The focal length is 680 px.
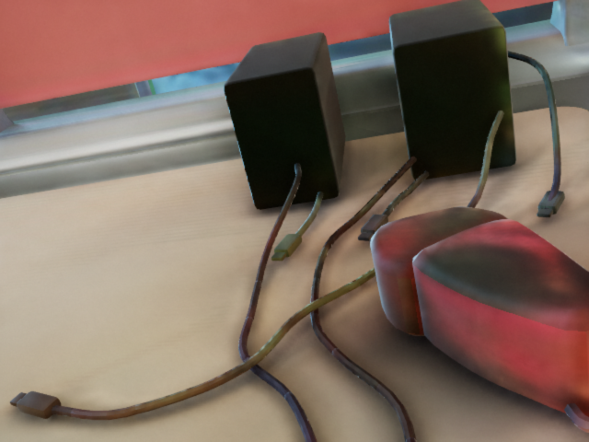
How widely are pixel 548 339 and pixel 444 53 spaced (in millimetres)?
252

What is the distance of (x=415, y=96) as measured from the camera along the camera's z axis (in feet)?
1.525

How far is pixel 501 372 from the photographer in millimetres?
276

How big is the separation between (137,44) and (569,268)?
19.64 inches

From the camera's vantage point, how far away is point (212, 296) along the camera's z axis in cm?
41.0

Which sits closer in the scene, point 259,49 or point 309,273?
point 309,273

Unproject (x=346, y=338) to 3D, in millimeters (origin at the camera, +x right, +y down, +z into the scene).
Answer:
(26, 59, 342)

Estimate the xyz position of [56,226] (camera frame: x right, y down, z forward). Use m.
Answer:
(-0.199, 0.005, 0.572)

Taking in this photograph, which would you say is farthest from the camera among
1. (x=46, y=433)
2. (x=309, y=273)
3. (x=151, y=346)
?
(x=309, y=273)

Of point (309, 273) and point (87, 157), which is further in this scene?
point (87, 157)

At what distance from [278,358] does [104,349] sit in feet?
0.352

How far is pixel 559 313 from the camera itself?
0.805 feet

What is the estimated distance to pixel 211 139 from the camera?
64.2cm

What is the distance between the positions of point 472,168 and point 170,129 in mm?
300

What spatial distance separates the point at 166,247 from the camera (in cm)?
48.8

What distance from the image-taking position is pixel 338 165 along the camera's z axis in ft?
1.682

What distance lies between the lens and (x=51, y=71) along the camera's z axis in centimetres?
67.4
